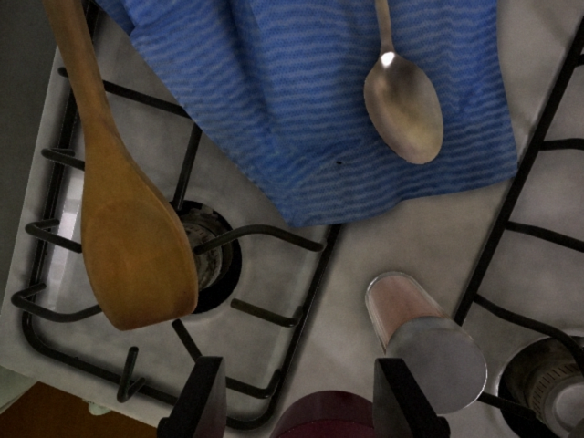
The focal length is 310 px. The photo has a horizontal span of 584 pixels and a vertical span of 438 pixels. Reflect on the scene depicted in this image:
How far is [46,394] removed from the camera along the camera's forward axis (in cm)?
138.3

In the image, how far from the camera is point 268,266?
263 mm

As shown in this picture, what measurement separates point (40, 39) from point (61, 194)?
173 millimetres

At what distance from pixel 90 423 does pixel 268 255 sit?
1682mm

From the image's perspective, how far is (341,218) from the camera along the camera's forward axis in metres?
0.206

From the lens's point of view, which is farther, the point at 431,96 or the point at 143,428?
the point at 143,428

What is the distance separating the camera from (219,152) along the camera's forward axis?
0.256 m

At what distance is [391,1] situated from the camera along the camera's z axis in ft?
0.597

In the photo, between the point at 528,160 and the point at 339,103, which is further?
the point at 528,160

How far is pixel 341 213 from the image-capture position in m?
0.204

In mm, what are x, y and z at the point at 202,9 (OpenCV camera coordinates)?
(-53, -124, 182)

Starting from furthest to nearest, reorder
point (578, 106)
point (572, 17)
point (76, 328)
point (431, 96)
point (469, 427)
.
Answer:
point (76, 328)
point (469, 427)
point (578, 106)
point (572, 17)
point (431, 96)

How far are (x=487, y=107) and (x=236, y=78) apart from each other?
168 mm

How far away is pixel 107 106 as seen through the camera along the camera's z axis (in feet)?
0.657

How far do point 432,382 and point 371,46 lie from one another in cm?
18.4

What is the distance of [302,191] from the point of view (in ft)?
0.668

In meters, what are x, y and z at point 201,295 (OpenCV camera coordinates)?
(-0.098, 0.082, 0.330)
